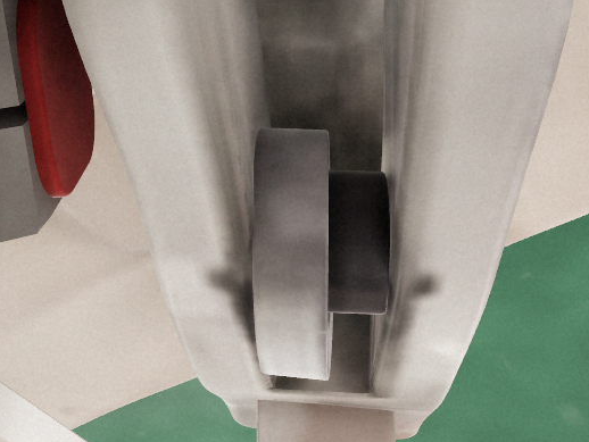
(1) Let me know the depth of the spot at pixel x=489, y=44. Measure in inches. Use a full sentence.
Solution: The estimated depth of the spot at pixel x=489, y=44 from the camera is 3.6 in.
(2) Calculate the distance from the spot at pixel x=55, y=39 to the spot at pixel x=370, y=121. Measure in inches. Use a full sentence.
Solution: Measured point to point, the spot at pixel x=55, y=39 and the spot at pixel x=370, y=121 are 3.6 in apart.
(3) How long would a straight line from the spot at pixel x=280, y=336 to the spot at pixel x=240, y=257 be in inches? Use a full sentence.
Solution: Between the spot at pixel x=280, y=336 and the spot at pixel x=240, y=257, the distance is 0.6 in.
(4) How much distance separates the camera from the spot at pixel x=55, y=39 in inches? Use a full sentence.
Solution: The spot at pixel x=55, y=39 is at a depth of 4.6 in.
